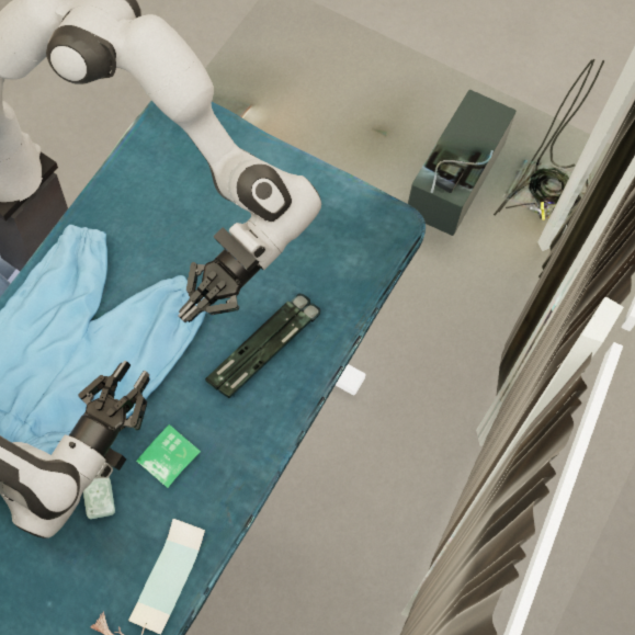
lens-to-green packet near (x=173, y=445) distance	217 cm
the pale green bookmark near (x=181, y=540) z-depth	209 cm
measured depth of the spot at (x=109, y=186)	241 cm
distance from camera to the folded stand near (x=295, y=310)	229 cm
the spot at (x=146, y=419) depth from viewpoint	220 cm
